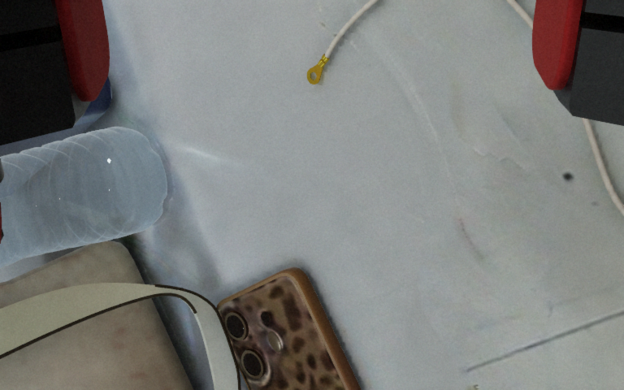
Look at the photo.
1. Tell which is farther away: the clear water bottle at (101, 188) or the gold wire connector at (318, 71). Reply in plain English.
That's the clear water bottle.
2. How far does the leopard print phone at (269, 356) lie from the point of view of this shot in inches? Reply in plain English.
It's 14.4 inches away.
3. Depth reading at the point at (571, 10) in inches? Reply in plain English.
About 5.0 inches from the camera.
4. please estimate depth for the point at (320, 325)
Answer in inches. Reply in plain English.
The depth is 13.4 inches.
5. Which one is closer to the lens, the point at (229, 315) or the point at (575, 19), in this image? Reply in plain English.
The point at (575, 19) is nearer.
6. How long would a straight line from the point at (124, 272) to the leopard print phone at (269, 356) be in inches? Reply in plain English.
~4.4 inches
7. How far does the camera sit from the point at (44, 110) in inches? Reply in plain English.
I'd say 5.2 inches.
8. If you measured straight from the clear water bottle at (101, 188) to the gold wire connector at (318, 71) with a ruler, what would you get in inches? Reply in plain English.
Roughly 5.4 inches.
